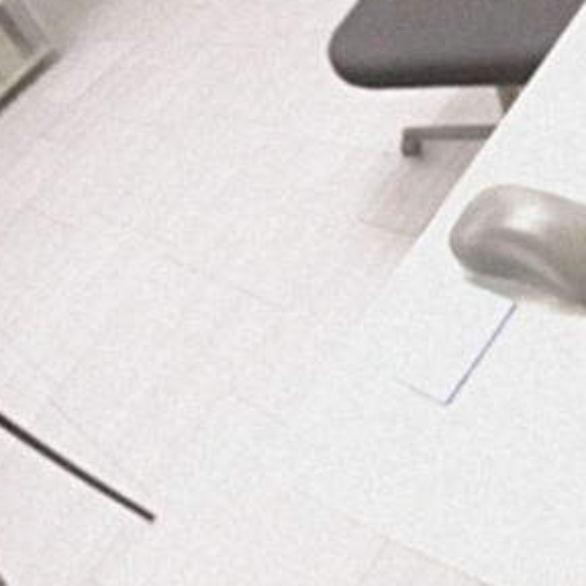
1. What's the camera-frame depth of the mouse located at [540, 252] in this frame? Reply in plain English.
It's 0.317m away.
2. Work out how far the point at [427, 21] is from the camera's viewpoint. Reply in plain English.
Around 1.044m.
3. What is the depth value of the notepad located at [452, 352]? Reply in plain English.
0.333m.
